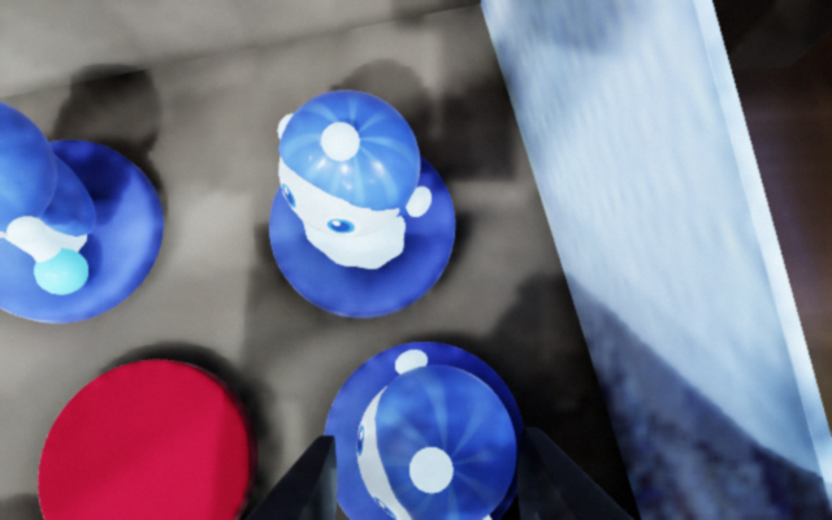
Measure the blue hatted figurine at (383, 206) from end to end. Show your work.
True size ≈ 4.3 cm
Endpoints: (274, 196), (454, 214)
Size in pixels = √((454 − 274)² + (214 − 196)²) = 181 px
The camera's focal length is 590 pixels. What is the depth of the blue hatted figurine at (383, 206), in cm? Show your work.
Depth = focal length × true size ÷ size in pixels = 590 × 4.3 ÷ 181 = 14.0 cm
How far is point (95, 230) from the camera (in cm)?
13.8
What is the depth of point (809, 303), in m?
0.15
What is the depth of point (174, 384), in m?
0.13
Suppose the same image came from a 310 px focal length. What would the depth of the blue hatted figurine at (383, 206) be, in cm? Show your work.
Depth = focal length × true size ÷ size in pixels = 310 × 4.3 ÷ 181 = 7.4 cm
